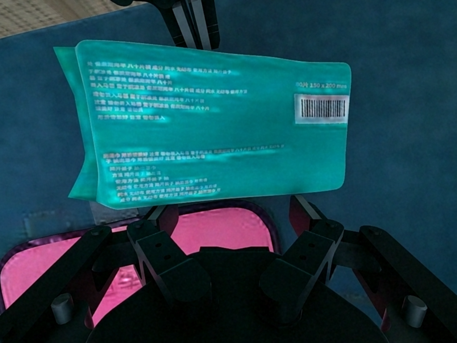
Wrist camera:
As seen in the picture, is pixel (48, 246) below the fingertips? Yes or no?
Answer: Yes
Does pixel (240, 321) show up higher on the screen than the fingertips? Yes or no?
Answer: No
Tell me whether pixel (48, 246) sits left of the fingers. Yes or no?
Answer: Yes
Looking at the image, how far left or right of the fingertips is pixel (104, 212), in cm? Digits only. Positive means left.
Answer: +13.3
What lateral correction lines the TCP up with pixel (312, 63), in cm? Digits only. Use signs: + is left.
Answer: -5.2
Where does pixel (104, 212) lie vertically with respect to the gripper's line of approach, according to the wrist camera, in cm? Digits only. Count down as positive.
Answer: +3.0
